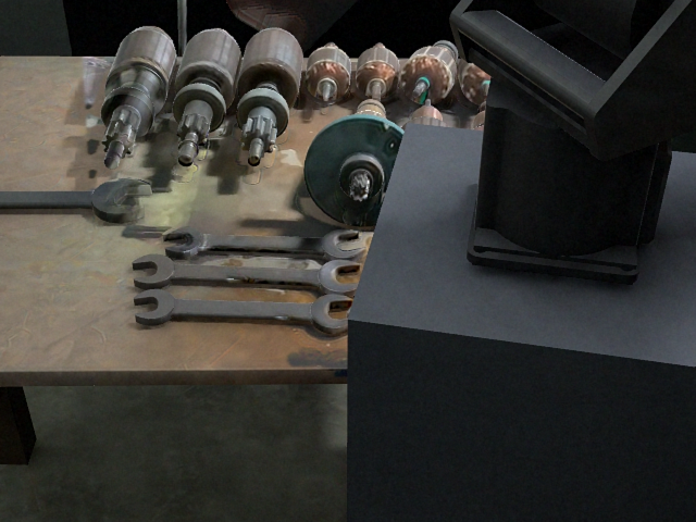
> Give an estimate of the distance between point (574, 289) and the large starter armature at (198, 71).
about 50.2 cm
> Give an estimate of the distance between point (248, 57) and point (556, 407).
about 52.9 cm
> Give an estimate of the distance between point (232, 446) and point (35, 94).
about 42.6 cm
> Give an estimate of the distance between point (376, 444) and point (533, 275).
about 9.2 cm
> Tell me the distance between the camera and the large starter armature at (198, 71).
about 82.8 cm
> distance camera point (376, 444)
about 42.2 cm
